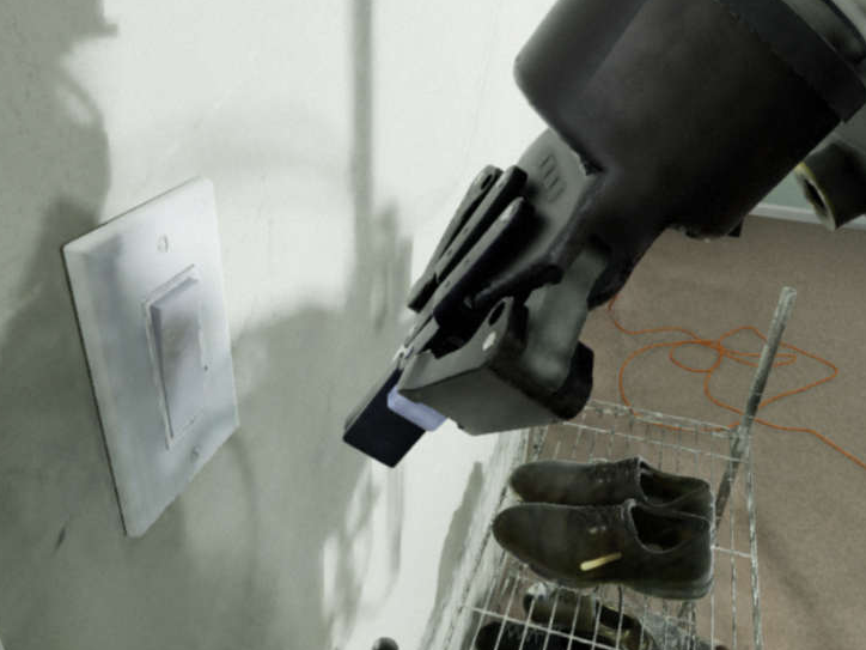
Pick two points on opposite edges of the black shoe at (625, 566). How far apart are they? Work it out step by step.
Real size ≈ 25.3 cm
Edges: (530, 570), (712, 563)
Apparent size = √((712 - 530)² + (570 - 563)²) = 182 px
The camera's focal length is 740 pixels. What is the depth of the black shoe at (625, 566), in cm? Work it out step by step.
Distance = focal length · real size / apparent size = 740 · 25.3 / 182 = 102.9 cm
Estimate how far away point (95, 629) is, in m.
0.284
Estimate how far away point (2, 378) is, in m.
0.219
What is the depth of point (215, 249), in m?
0.304
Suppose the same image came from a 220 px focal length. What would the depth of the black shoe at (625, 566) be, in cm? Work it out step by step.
Distance = focal length · real size / apparent size = 220 · 25.3 / 182 = 30.6 cm
